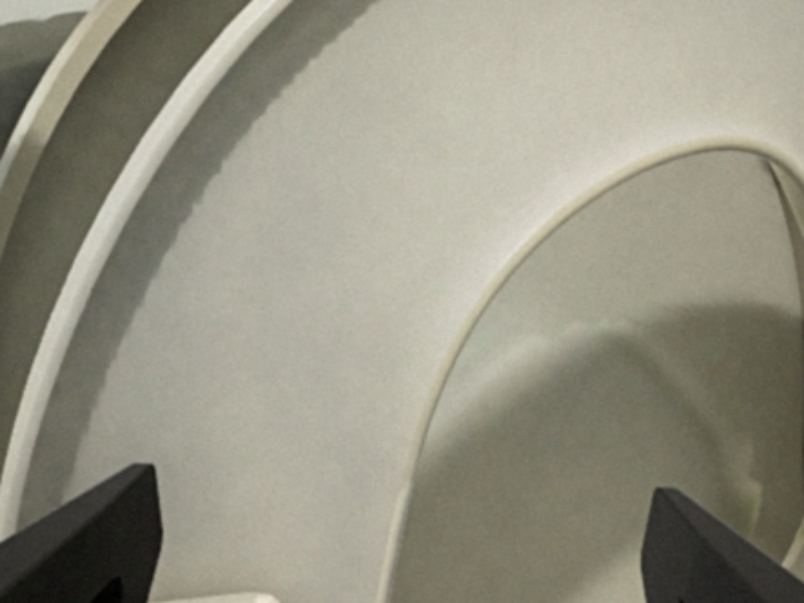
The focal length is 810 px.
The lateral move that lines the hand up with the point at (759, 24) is 8.0 cm to the right.
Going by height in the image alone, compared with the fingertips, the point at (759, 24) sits higher.
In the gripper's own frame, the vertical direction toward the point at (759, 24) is up.
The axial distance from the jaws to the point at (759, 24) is 11.0 cm.
